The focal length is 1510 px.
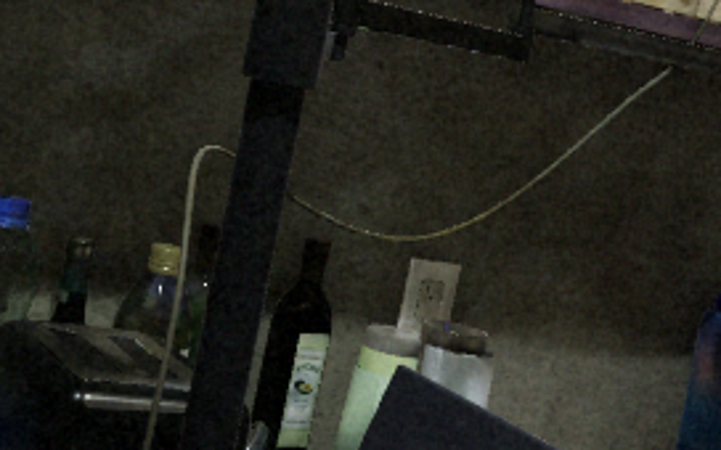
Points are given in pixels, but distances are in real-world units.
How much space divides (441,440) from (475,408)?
0.026 m

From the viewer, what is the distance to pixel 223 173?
1.653 m

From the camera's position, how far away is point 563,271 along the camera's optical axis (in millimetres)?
1887

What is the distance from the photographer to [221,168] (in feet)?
5.415

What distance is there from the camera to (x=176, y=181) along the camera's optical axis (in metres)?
1.629

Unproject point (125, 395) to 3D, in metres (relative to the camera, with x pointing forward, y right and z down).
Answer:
(1.203, -0.188, 0.137)

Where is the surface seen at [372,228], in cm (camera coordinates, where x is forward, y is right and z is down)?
(175.2, 1.3, 0.5)

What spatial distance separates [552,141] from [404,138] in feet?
0.674

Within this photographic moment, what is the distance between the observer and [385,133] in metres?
1.737

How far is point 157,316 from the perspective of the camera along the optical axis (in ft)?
4.959

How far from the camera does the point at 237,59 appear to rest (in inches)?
64.40

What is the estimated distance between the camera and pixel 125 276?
162.2 centimetres

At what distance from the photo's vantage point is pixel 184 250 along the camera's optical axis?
884 millimetres

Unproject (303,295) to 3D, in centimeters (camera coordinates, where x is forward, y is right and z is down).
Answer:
(165.8, -6.3, 7.7)

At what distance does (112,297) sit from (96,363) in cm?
35.4
